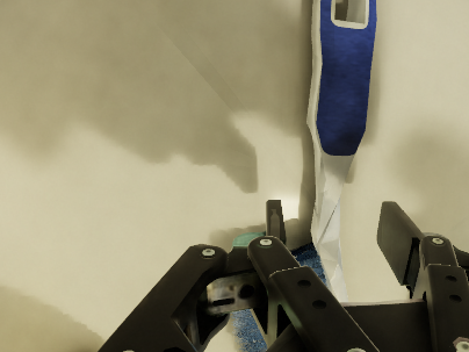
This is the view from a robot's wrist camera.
**Question:** Side of the spot at pixel x=369, y=271 with respect to the end effector: left or right?
**Answer:** Right.

**Question:** Need depth of the blue brush at x=332, y=48 from the camera.
**Answer:** Approximately 0.149 m.

**Question:** How far back from the lens is the spot at pixel x=369, y=271?
**Answer:** Approximately 0.222 m.

**Question:** I'm the arm. In my wrist camera, how far is the blue brush at x=332, y=48 above or below where I'm pointing?
**Answer:** Up by 0.075 m.

**Question:** From the hand camera, give the spot at pixel x=369, y=271's vertical offset from the gripper centerline.
**Answer:** Down by 0.052 m.

